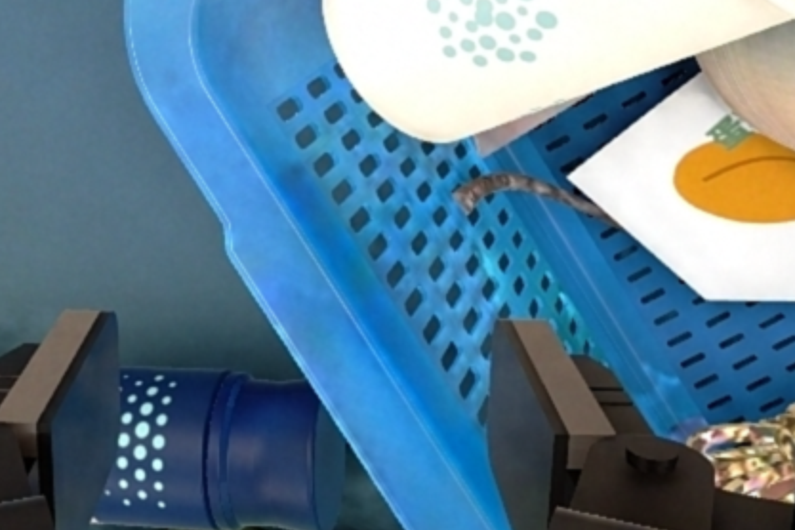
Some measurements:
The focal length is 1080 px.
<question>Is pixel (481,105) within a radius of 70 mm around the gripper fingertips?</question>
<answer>no</answer>
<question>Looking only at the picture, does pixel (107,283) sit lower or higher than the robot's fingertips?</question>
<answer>higher</answer>
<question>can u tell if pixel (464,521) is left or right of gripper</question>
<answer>right</answer>
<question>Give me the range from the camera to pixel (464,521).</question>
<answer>230 mm</answer>
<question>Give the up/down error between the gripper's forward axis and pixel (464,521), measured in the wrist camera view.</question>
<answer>down: 62 mm</answer>
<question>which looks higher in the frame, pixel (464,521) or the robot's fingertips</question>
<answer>the robot's fingertips</answer>
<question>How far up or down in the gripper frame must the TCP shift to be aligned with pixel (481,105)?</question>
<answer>up: 25 mm</answer>
